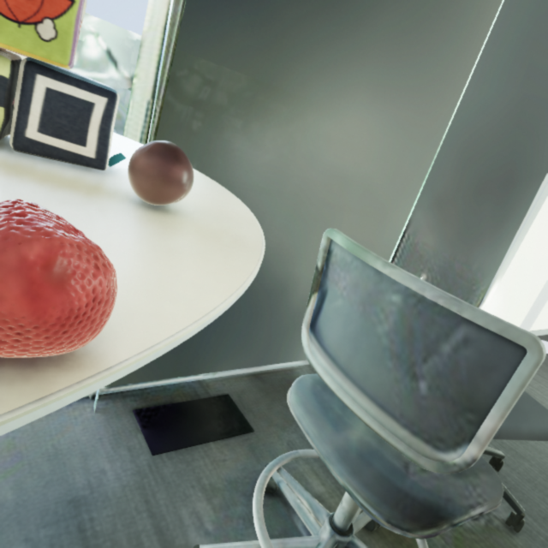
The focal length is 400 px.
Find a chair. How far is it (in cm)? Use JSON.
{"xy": [406, 384], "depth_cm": 67.7}
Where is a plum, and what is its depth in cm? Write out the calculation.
Position in the image: (163, 178)
Edge pixels: (145, 144), (174, 202)
Span in the image = √((174 − 145)² + (202 − 144)²) = 65 px
Real span ≈ 5.1 cm
Distance from the camera = focal length × real span / span in the image = 400 × 5.1 / 65 = 31.4 cm
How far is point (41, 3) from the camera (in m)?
0.322
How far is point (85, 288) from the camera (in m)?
0.109
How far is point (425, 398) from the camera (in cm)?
65.8
